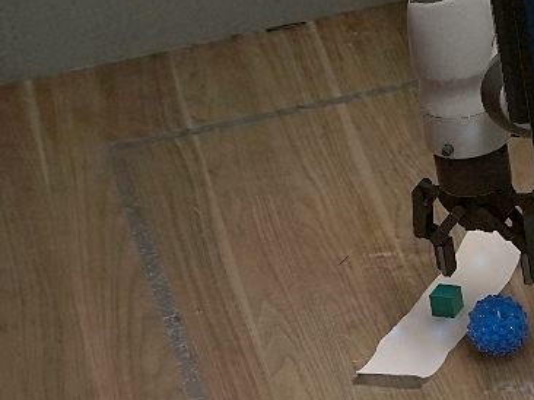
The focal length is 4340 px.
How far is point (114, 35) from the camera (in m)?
5.17
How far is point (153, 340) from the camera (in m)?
4.58
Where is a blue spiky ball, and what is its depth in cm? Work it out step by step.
Pixel: (496, 336)
Edge pixels: (497, 294), (497, 355)
Size in pixels = 355 - 294 = 61 px
True size ≈ 6.3 cm
Depth = focal length × true size / size in pixels = 4340 × 6.3 / 61 = 448.2 cm
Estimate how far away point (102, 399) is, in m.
4.49
